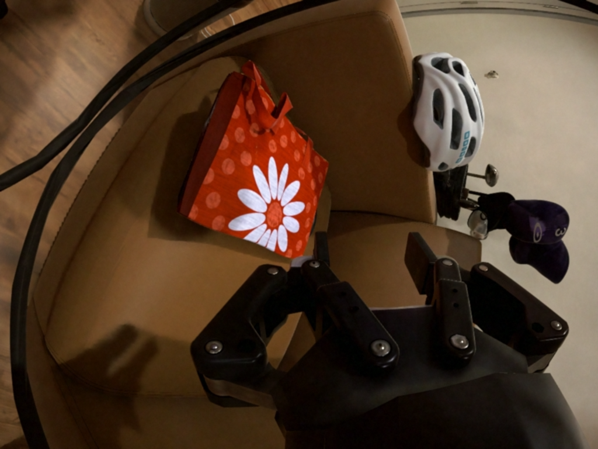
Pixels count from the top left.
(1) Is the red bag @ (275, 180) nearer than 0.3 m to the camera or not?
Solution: No.
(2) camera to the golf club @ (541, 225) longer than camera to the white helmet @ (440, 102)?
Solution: Yes.
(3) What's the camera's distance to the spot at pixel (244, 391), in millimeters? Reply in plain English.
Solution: The distance from the camera to the spot at pixel (244, 391) is 73 mm.
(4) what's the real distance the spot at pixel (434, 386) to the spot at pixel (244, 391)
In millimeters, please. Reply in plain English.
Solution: The spot at pixel (244, 391) lies at a distance from the spot at pixel (434, 386) of about 55 mm.
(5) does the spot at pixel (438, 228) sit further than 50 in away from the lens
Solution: No.
